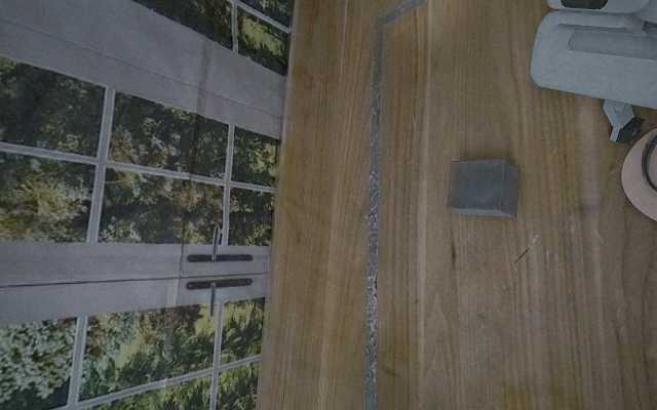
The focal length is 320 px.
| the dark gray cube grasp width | 74mm |
